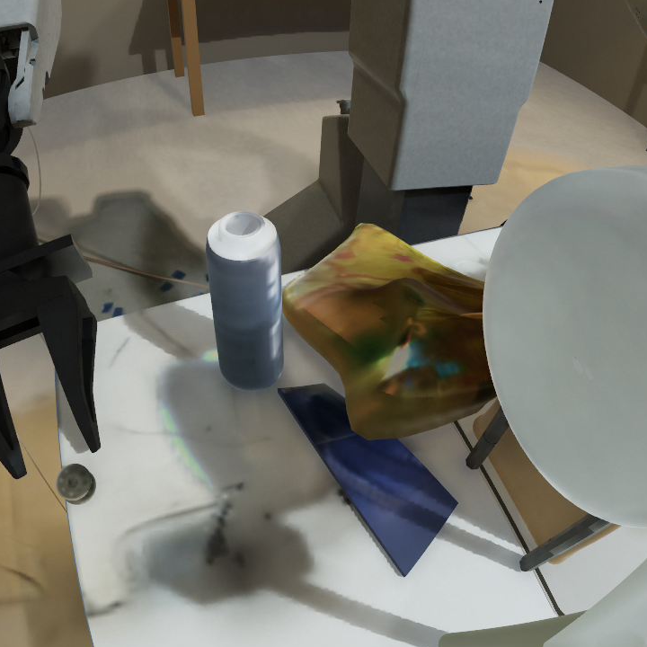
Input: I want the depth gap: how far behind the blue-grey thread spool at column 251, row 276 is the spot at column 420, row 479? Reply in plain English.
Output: 0.039 metres more distance.
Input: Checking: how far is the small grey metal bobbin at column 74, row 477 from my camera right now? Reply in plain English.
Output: 0.213 metres from the camera.
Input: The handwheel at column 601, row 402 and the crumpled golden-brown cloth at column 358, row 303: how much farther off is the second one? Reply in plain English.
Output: 0.184 metres farther.
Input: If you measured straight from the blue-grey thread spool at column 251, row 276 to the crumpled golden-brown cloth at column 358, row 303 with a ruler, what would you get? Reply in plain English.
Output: They're about 0.096 metres apart.
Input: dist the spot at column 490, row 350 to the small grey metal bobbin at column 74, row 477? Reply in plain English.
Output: Roughly 0.220 metres.
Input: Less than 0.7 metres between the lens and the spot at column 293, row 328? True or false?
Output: true
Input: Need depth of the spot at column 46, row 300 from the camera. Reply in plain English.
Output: Roughly 0.177 metres from the viewpoint.
